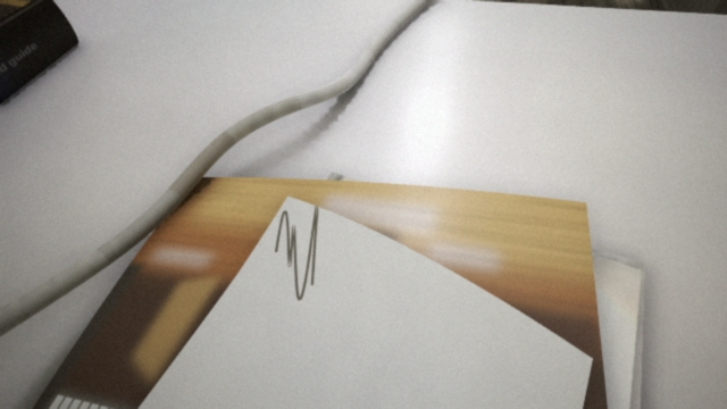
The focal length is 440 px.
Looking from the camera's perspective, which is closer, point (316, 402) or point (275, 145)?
point (316, 402)

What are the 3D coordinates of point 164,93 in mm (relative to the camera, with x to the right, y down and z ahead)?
(-149, -83, 328)

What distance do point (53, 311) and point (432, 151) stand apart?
0.22 meters

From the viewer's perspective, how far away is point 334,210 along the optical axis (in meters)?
0.22

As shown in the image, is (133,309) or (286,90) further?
(286,90)

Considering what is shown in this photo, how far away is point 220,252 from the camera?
20.8 centimetres

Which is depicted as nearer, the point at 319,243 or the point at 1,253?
the point at 319,243

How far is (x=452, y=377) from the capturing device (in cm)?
16.1

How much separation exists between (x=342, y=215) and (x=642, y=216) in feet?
0.53

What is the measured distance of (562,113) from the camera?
0.29m

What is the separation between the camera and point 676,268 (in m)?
0.21

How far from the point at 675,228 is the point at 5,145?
0.42 metres

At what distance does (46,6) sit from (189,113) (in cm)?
16.0

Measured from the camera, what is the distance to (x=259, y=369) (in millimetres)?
168

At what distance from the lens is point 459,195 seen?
217 mm

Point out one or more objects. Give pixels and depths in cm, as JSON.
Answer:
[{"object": "magazine", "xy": [536, 263], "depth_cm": 19.2}]

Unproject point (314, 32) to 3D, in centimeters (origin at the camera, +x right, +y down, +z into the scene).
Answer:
(-4.2, -14.6, 37.2)

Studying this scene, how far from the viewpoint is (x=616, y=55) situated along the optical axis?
32.8 cm
